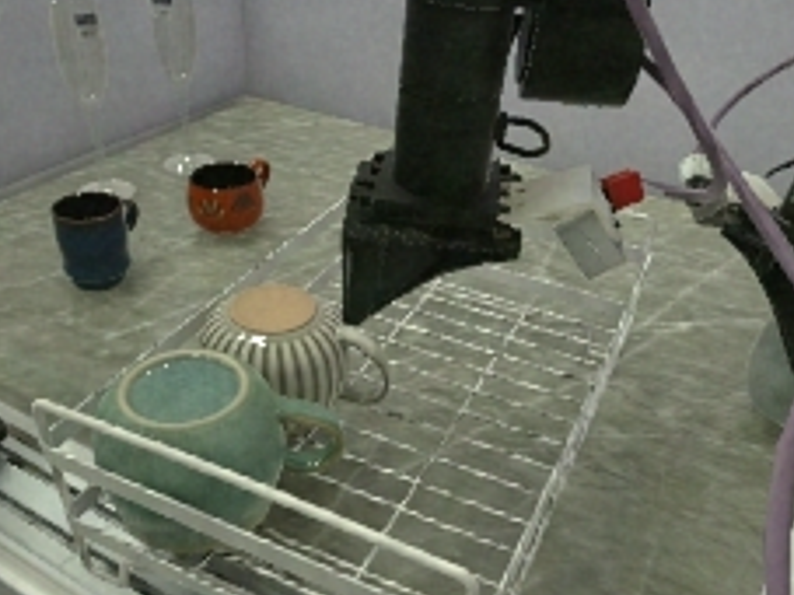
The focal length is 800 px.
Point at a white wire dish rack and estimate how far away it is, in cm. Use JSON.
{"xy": [134, 491], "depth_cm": 41.6}
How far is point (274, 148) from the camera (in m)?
1.083
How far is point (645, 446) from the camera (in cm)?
61.8
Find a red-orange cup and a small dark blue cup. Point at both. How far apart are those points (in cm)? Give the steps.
Red-orange cup: at (225, 183), depth ~ 90.8 cm
Small dark blue cup: at (96, 267), depth ~ 75.2 cm
Gap across the image ~ 14.1 cm
Depth gap = 90.8 - 75.2 = 15.6 cm
Distance = sqrt(gap across the image**2 + depth gap**2) = sqrt(14.1**2 + 15.6**2) = 21.0 cm
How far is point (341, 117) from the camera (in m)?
1.191
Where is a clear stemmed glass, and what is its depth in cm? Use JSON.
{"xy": [85, 82], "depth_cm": 85.6}
